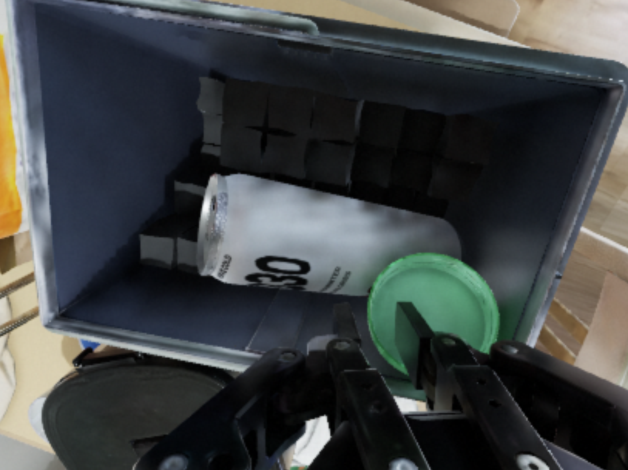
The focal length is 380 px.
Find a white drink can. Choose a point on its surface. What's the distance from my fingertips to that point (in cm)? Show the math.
Where the fingertips would meet: at (372, 324), depth ≈ 17.6 cm
White drink can: at (297, 242), depth ≈ 17.7 cm
Forward = object depth - fingertip depth = 17.7 - 17.6 = 0.1 cm
Right of the fingertips ≈ -3.4 cm
Down from the fingertips ≈ -3.7 cm
Distance = √(forward² + right² + down²) = √(0.1² + (-3.4)² + (-3.7)²) = 5.0 cm
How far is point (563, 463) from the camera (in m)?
0.08
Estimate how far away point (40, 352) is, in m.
0.66
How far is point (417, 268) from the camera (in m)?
0.20
